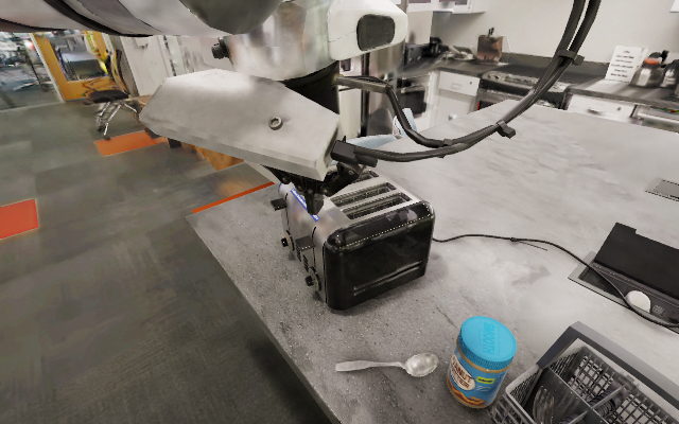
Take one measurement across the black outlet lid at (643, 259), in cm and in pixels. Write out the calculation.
Actual span: about 8.8 cm
Endpoints: (636, 277), (653, 239)
Span in pixels = sqrt((653 - 636)^2 + (277 - 239)^2) = 42 px
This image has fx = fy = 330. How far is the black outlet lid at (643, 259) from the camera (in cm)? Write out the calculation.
Distance from the camera = focal length * actual span / span in pixels = 330 * 8.8 / 42 = 69.1 cm
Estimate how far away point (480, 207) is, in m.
0.945
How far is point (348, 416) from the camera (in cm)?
48.7
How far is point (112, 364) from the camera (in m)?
1.599
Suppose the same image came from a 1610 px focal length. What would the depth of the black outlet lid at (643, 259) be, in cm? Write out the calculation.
Distance from the camera = focal length * actual span / span in pixels = 1610 * 8.8 / 42 = 337.3 cm
